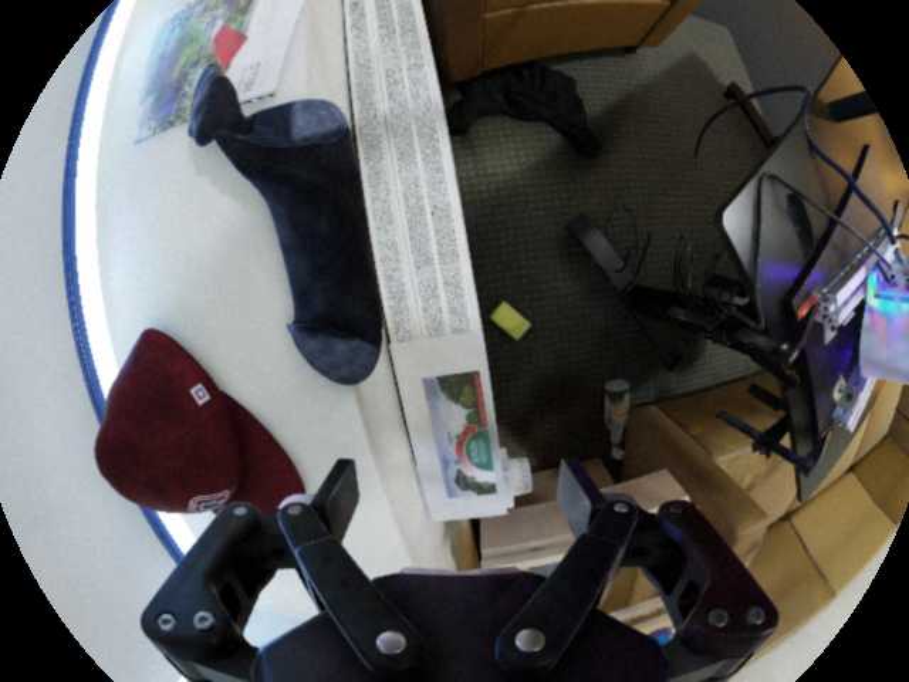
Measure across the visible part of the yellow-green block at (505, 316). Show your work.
Real size ~ 11.3 cm
Edge pixels: (496, 308), (523, 332)
Size in pixels = sqrt((523 - 496)**2 + (332 - 308)**2) = 36 px
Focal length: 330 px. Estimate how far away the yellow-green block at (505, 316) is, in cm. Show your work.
Distance from the camera = focal length * real size / size in pixels = 330 * 11.3 / 36 = 103.6 cm
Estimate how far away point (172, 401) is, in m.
0.218
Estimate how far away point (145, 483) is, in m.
0.186
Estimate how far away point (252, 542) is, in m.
0.075
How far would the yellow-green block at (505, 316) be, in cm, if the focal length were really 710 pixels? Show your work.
Distance from the camera = focal length * real size / size in pixels = 710 * 11.3 / 36 = 222.9 cm
